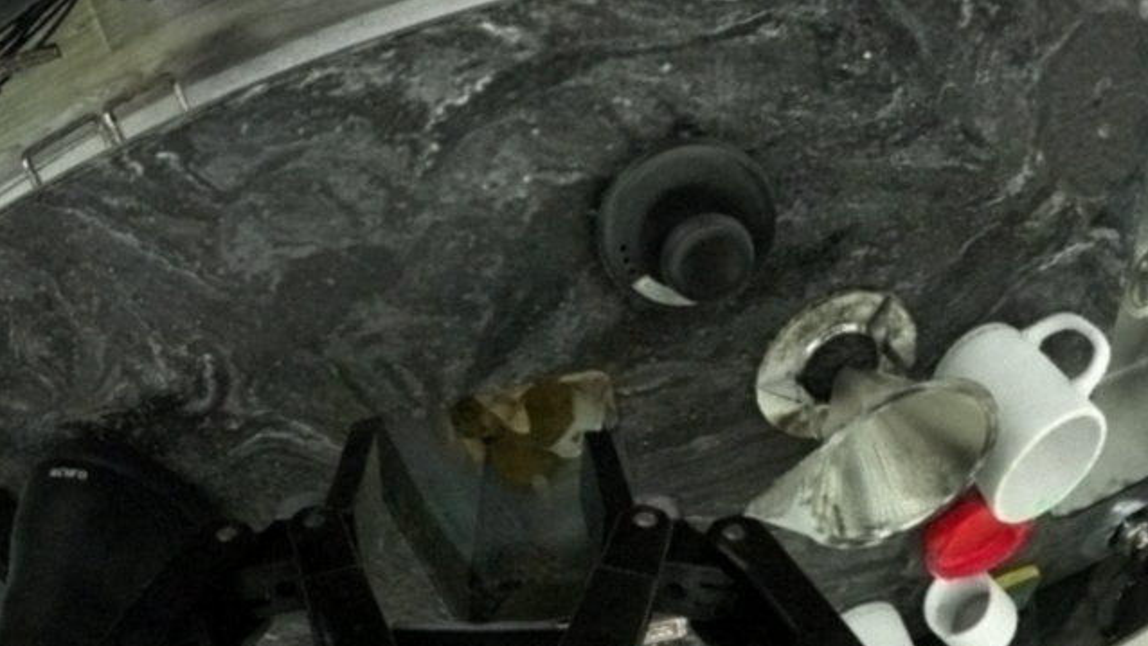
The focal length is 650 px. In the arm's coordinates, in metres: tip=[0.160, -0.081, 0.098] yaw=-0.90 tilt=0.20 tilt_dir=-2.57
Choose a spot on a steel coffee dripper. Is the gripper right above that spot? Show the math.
Steel coffee dripper: at (880, 436)
Going straight down, the gripper lands at: (487, 249)
Offset right in the picture: about 0.207 m
Offset up in the picture: about -0.080 m
Picture right, in the arm's axes = (cos(yaw), sin(yaw)) = (cos(-0.90), sin(-0.90)) = (0.622, -0.783)
Picture up, in the arm's axes = (-sin(yaw), cos(yaw)) = (0.783, 0.622)
Move = offset right * picture right + offset up * picture up = 0.207 * (0.622, -0.783) + (-0.080) * (0.783, 0.622) = (0.066, -0.212) m
New position = tip + move = (0.160, -0.081) + (0.066, -0.212) = (0.226, -0.293) m
Distance to move = sqrt(0.066^2 + (-0.212)^2) = 0.222 m
Lined up (within 0.02 m)? 0.222 >= 0.02, so no
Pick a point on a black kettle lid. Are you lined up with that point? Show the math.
Black kettle lid: at (688, 213)
Going straight down, the gripper lands at: (487, 249)
Offset right in the picture: about 0.083 m
Offset up in the picture: about 0.027 m
Picture right, in the arm's axes = (cos(yaw), sin(yaw)) = (cos(-0.90), sin(-0.90)) = (0.622, -0.783)
Picture up, in the arm's axes = (-sin(yaw), cos(yaw)) = (0.783, 0.622)
Move = offset right * picture right + offset up * picture up = 0.083 * (0.622, -0.783) + 0.027 * (0.783, 0.622) = (0.073, -0.048) m
New position = tip + move = (0.160, -0.081) + (0.073, -0.048) = (0.233, -0.129) m
Distance to move = sqrt(0.073^2 + (-0.048)^2) = 0.087 m
Lined up (within 0.02 m)? 0.087 >= 0.02, so no
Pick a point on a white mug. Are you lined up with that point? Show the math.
White mug: at (1021, 466)
Going straight down, the gripper lands at: (487, 249)
Offset right in the picture: about 0.315 m
Offset up in the picture: about -0.095 m
Picture right, in the arm's axes = (cos(yaw), sin(yaw)) = (cos(-0.90), sin(-0.90)) = (0.622, -0.783)
Picture up, in the arm's axes = (-sin(yaw), cos(yaw)) = (0.783, 0.622)
Move = offset right * picture right + offset up * picture up = 0.315 * (0.622, -0.783) + (-0.095) * (0.783, 0.622) = (0.122, -0.306) m
New position = tip + move = (0.160, -0.081) + (0.122, -0.306) = (0.282, -0.387) m
Distance to move = sqrt(0.122^2 + (-0.306)^2) = 0.329 m
Lined up (within 0.02 m)? 0.329 >= 0.02, so no
